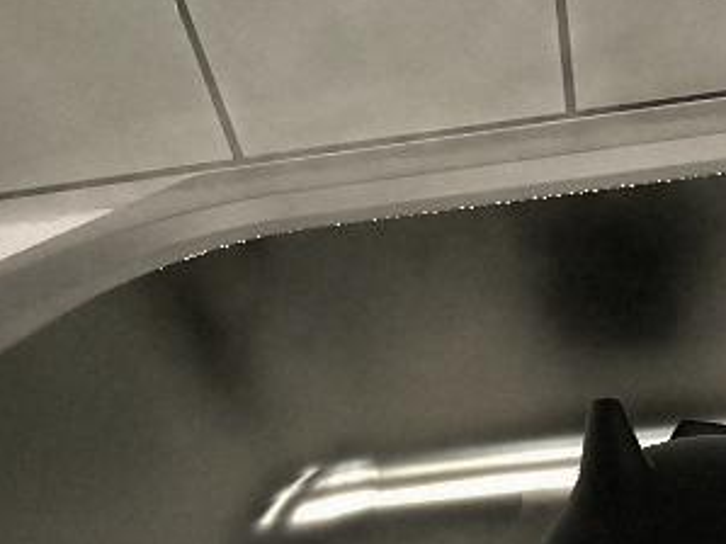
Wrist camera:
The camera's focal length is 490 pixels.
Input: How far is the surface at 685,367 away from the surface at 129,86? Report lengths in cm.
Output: Somewhere around 33 cm.
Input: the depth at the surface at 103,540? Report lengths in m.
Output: I'd estimate 0.17 m.
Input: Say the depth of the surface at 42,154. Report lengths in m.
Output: 0.37 m from the camera.
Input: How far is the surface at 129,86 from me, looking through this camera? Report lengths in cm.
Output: I'd say 34 cm.
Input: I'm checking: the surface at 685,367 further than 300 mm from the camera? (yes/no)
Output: no
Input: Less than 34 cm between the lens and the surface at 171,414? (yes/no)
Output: yes
